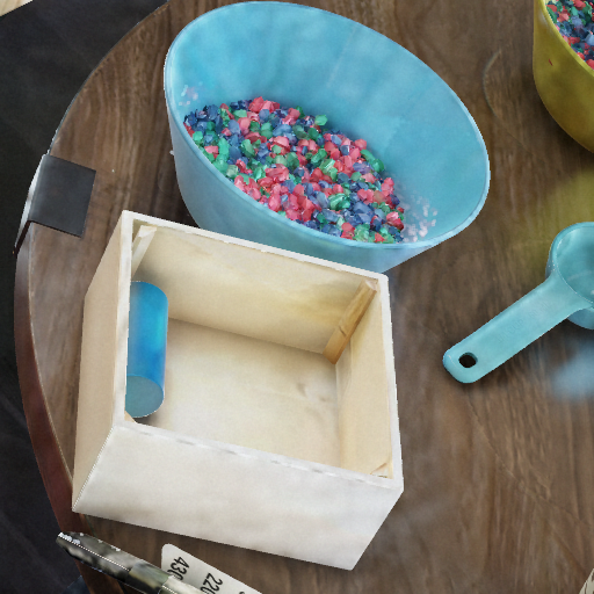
<question>Give the depth of the blue scoop near (571,291) relative to the camera. Tell me briefly.</question>
<answer>Approximately 44.1 inches.</answer>
<question>If I'm looking through this camera, how far away is the point at (498,306)? Tell me briefly.</question>
<answer>44.8 inches from the camera.</answer>
<question>What's the 3D distance the blue scoop near (571,291) to the wooden box near (279,368)? Tell me briefly.</question>
<answer>approx 7.0 inches</answer>
